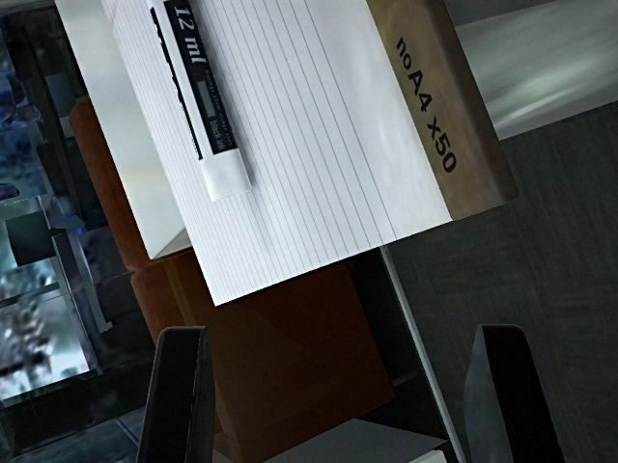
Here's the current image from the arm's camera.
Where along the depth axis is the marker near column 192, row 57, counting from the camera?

Roughly 11.4in from the viewpoint.

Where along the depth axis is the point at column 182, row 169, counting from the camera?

Roughly 15.7in from the viewpoint.

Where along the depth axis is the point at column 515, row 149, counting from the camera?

Roughly 69.6in from the viewpoint.

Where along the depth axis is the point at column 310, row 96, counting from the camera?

Roughly 8.9in from the viewpoint.

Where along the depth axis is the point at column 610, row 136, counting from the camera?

Roughly 58.7in from the viewpoint.

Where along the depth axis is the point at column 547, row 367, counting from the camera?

Roughly 76.0in from the viewpoint.

